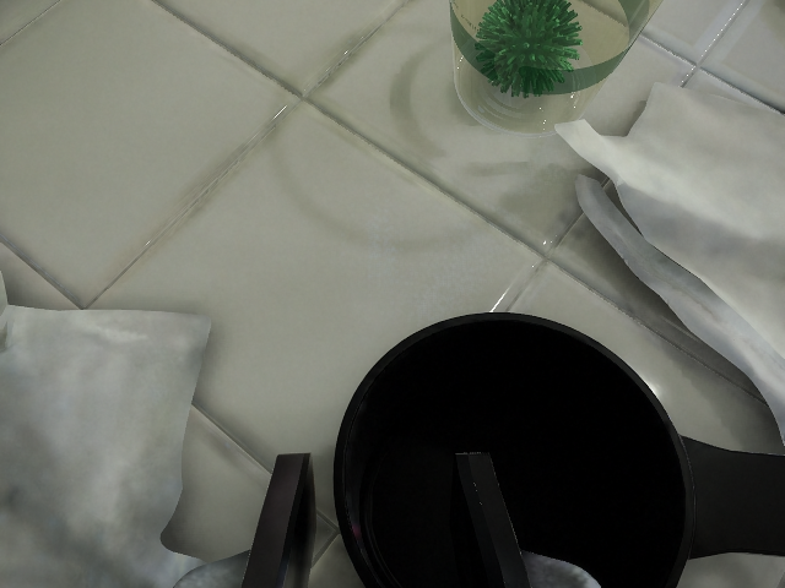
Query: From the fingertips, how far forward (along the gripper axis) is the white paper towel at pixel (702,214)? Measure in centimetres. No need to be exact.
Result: 10 cm
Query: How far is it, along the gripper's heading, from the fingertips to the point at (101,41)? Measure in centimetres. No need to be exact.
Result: 18 cm
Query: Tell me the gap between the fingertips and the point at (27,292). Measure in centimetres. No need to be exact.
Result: 15 cm
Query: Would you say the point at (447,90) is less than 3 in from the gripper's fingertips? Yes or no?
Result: no
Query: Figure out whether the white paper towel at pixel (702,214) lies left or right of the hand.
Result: right
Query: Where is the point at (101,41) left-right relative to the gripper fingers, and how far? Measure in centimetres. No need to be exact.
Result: left: 11 cm
